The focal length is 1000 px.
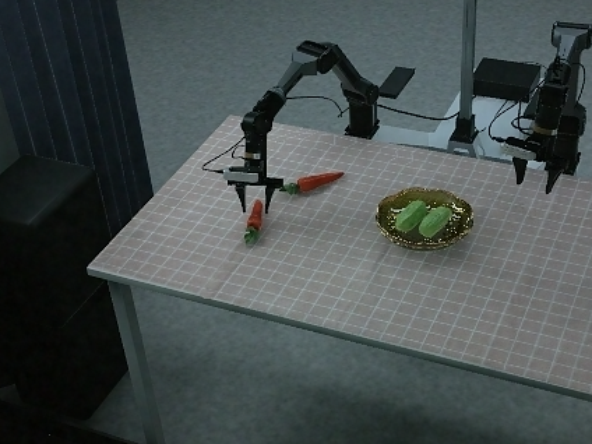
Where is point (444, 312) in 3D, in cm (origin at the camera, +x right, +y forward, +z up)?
(34.7, 232.8, -21.0)

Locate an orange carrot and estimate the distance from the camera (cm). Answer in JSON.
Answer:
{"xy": [293, 189], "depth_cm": 273.3}

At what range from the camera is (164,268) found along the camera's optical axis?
2533mm

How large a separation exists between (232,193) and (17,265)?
0.629m

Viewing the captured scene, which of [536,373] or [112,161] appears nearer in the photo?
[536,373]

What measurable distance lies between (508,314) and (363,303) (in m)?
0.339

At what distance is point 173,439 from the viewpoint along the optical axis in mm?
3064

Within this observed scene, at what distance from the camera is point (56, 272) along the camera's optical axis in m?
2.820

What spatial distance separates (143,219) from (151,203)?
0.078 m

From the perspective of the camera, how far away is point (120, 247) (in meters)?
2.617

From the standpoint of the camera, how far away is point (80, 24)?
3222 millimetres

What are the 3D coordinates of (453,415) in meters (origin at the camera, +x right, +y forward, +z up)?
(0.483, 3.058, -0.595)

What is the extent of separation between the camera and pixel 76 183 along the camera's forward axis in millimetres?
2848

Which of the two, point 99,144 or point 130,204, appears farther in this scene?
point 130,204

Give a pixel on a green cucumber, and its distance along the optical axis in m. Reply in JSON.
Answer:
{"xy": [409, 212], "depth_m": 2.549}

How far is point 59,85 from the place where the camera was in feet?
10.478

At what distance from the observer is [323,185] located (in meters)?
2.786

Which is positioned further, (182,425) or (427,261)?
(182,425)

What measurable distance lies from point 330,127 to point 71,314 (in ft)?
6.143
